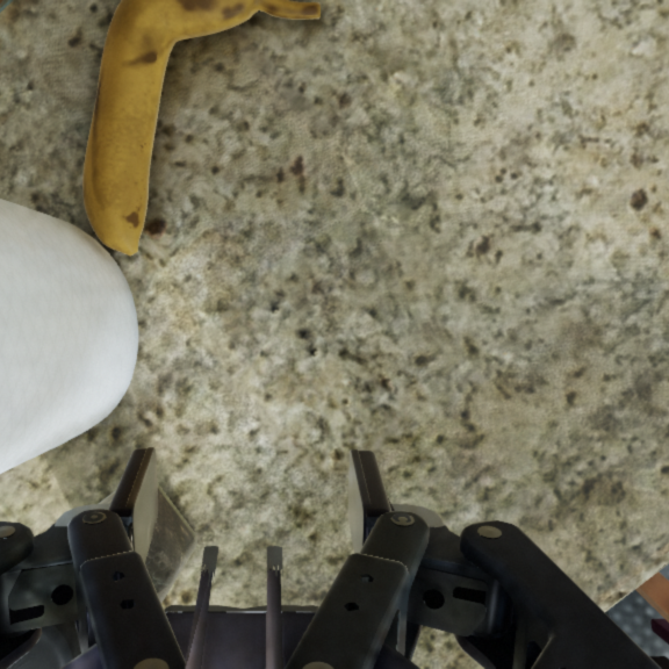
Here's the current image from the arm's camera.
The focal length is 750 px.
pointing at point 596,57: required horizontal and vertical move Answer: 183 mm to the right, 133 mm up
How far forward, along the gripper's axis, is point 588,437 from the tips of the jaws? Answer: Around 193 mm
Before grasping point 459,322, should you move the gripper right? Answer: Yes
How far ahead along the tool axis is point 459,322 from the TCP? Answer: Around 214 mm
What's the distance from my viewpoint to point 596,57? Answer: Around 414 mm
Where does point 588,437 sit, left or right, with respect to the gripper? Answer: Right
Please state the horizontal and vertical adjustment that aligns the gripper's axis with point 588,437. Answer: 181 mm to the right, 72 mm down
